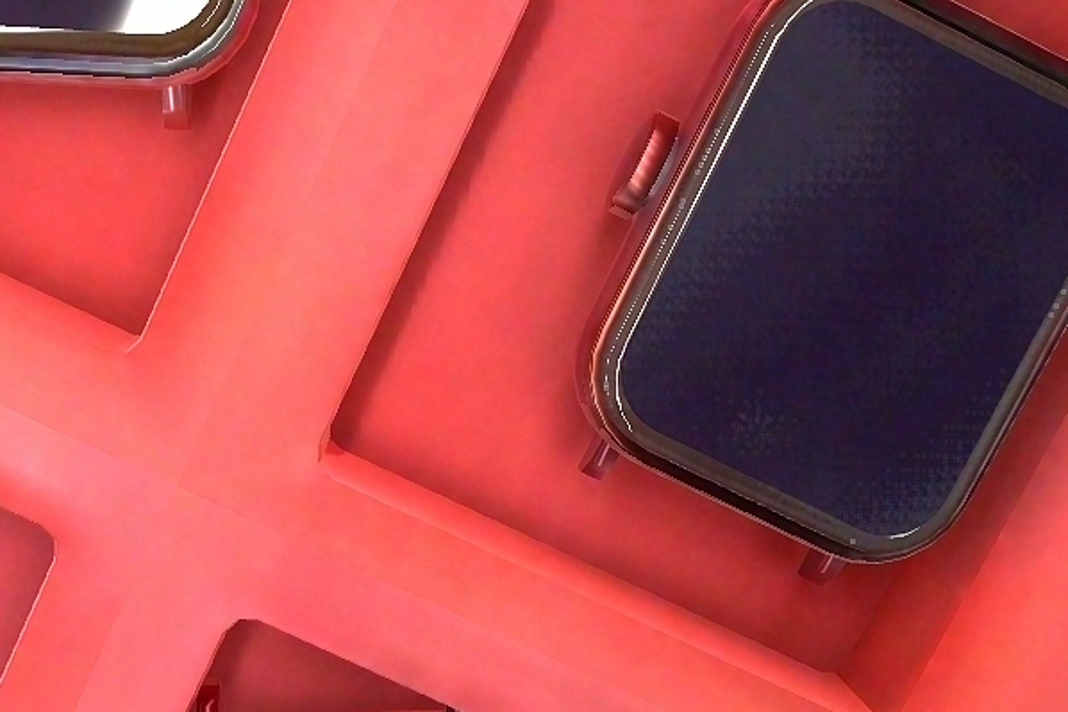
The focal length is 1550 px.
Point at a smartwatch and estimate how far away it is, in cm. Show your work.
Pixel: (797, 206)
Edge pixels: (619, 166), (1042, 367)
Size in pixels = √((1042 − 619)² + (367 − 166)²) = 468 px
Physical size ≈ 3.8 cm
Depth = focal length × physical size ÷ size in pixels = 1550 × 3.8 ÷ 468 = 12.6 cm
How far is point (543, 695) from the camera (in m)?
0.130
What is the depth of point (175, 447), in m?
0.126
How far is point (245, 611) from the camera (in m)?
0.129
